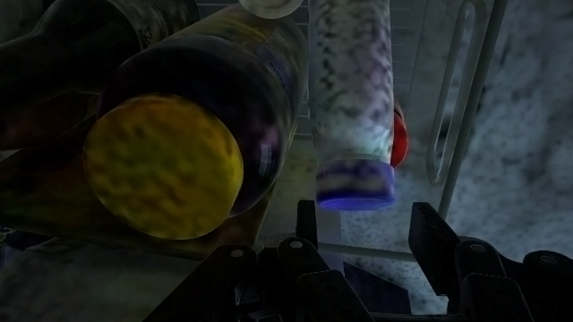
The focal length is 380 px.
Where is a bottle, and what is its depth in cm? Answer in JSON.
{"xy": [344, 131], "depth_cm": 16.4}
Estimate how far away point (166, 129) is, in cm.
12.2
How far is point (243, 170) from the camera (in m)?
0.148
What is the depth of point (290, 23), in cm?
23.7
